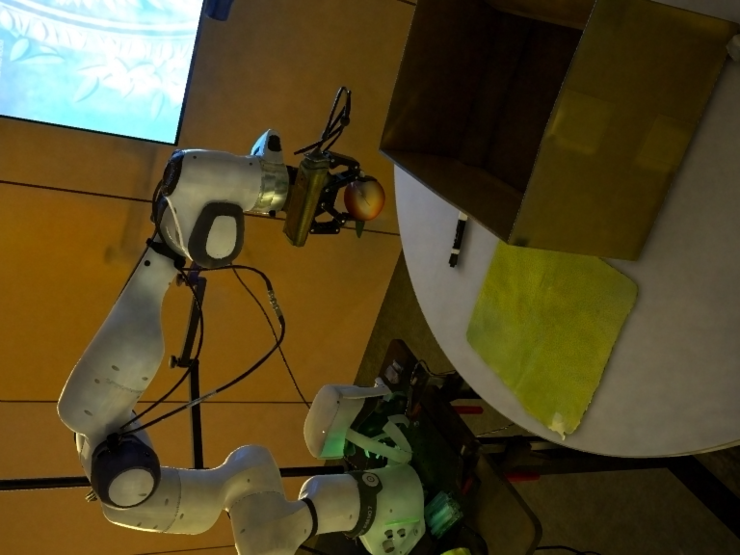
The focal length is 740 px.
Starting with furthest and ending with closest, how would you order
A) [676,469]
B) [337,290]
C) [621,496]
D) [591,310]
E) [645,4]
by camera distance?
[337,290] > [621,496] > [676,469] > [591,310] > [645,4]

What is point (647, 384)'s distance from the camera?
44.97 inches

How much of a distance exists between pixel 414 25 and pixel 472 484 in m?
0.876

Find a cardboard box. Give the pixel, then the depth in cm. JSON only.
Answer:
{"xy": [564, 132], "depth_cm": 100.7}

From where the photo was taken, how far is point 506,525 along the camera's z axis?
1.369 m

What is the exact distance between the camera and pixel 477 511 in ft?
4.742

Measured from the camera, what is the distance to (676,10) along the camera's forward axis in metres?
0.991

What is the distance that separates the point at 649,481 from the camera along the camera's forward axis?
1.984m

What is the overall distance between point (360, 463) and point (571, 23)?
1.160 metres

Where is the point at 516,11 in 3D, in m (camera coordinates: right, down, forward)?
(0.261, -0.472, 1.311)

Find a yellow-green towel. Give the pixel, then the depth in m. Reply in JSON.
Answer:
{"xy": [546, 334], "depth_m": 1.339}

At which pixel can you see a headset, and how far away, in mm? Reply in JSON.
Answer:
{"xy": [330, 418], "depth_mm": 1564}

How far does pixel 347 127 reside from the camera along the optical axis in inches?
110.67

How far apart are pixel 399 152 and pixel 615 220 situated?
0.467 m

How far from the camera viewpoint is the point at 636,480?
202.3cm

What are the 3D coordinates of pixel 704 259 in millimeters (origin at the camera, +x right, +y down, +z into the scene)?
(486, -26, 1073)

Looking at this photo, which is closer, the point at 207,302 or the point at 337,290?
the point at 207,302

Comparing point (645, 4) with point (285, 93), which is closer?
point (645, 4)

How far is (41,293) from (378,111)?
1405 mm

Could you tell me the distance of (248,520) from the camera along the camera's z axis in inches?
52.97
